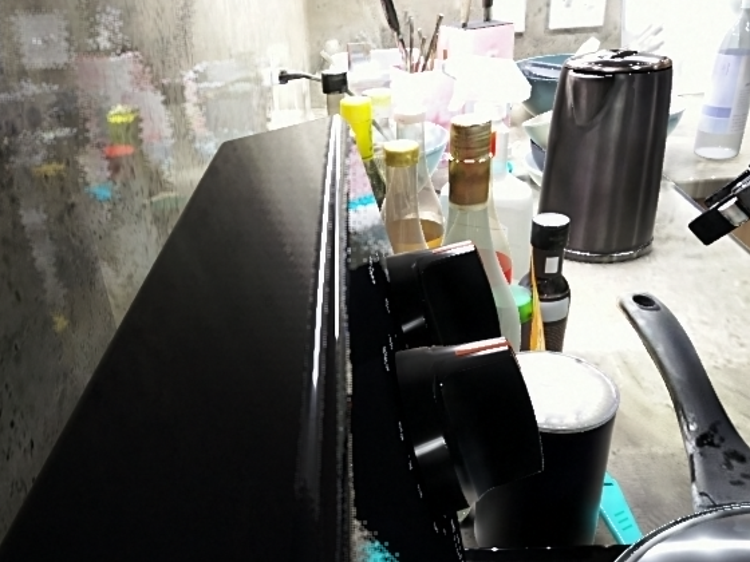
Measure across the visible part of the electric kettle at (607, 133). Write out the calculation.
Actual span ≈ 24.2 cm
Edge pixels: (591, 252), (620, 49)
Span in the image = √((620 − 591)² + (252 − 49)²) = 205 px
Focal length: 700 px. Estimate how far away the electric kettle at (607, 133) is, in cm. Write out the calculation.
Depth = focal length × actual span / span in the image = 700 × 24.2 / 205 = 82.6 cm
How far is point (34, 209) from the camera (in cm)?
24.8
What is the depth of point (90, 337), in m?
0.293
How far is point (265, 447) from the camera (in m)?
0.122
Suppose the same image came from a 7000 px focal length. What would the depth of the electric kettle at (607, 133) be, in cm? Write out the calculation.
Depth = focal length × actual span / span in the image = 7000 × 24.2 / 205 = 826.3 cm
